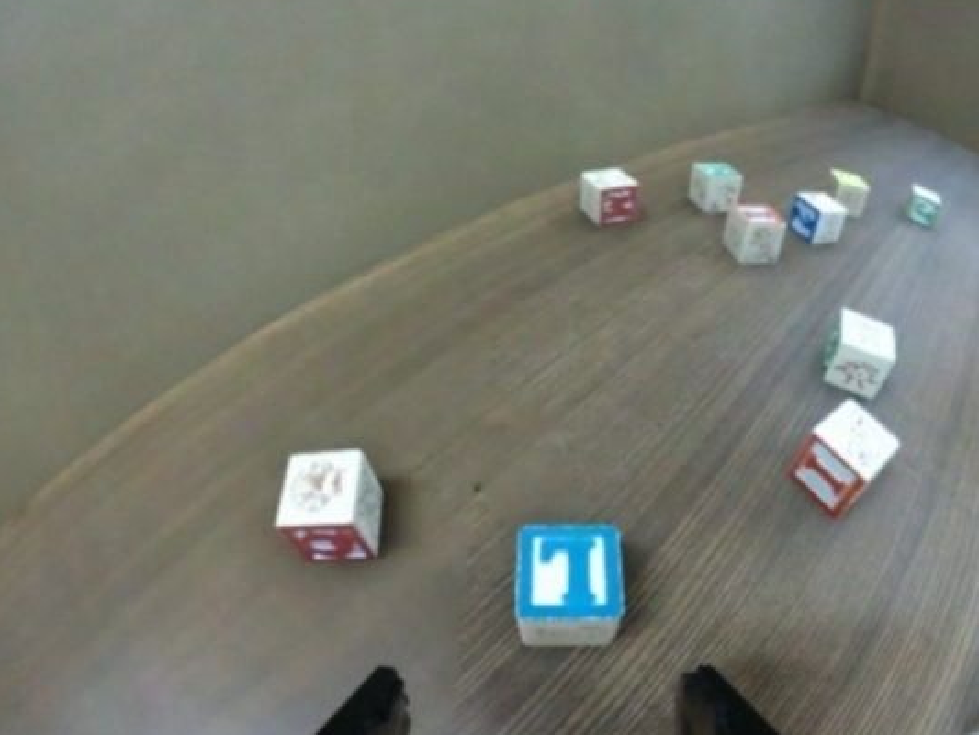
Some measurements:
Measure how far the white block at 851,454 sits above or below the gripper's centerline in the wrist view. [cm] Count up as positive.
+0.7

Would the gripper still be short of the spot at pixel 605,305 after advancing 10 centimetres in the direction it points? True or false?
true

am I lined up on the spot at pixel 573,219 to within 4 centimetres
True or false?
false

Still short of the white block at 851,454 after the jaws advance 4 centimetres straight ahead? True or false?
true

If I want the jaws centered on the spot at pixel 605,305 vertically in the wrist view, how far up or down do I go? [cm] Positive means up.
+3.0

How far must the jaws travel forward to reach the level of the spot at pixel 169,596? [cm]
5.5

Which way should the end effector shift to line up with the white block at 851,454, left or right?
right

